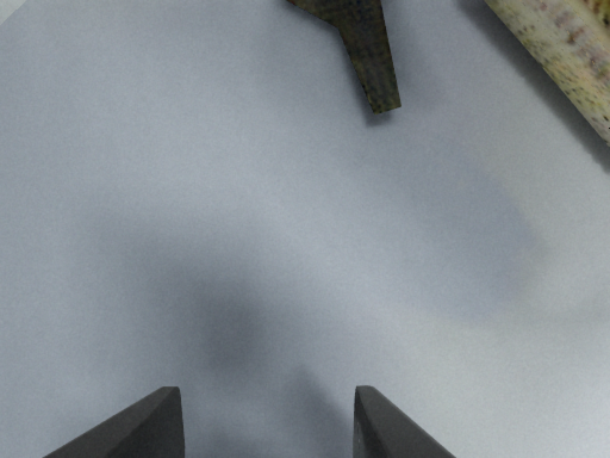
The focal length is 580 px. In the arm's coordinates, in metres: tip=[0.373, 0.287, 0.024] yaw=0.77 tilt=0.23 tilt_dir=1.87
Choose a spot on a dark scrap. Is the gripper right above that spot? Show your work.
Dark scrap: pixel (361, 47)
Going straight down, the gripper lands at: (258, 310)
Error right in the picture ≈ 0.027 m
Error up in the picture ≈ 0.068 m
Picture right, in the arm's axes = (cos(yaw), sin(yaw)) = (cos(0.77), sin(0.77)) = (0.718, 0.696)
Picture up, in the arm's axes = (-sin(yaw), cos(yaw)) = (-0.696, 0.718)
Move = error right · picture right + error up · picture up = 0.027 · (0.718, 0.696) + 0.068 · (-0.696, 0.718) = (-0.028, 0.068) m
Target = tip + move = (0.373, 0.287) + (-0.028, 0.068) = (0.345, 0.355) m
Length of the move = √((-0.028)² + 0.068²) = 0.074 m
Lined up (within 0.02 m)? 0.074 ≥ 0.02, so no
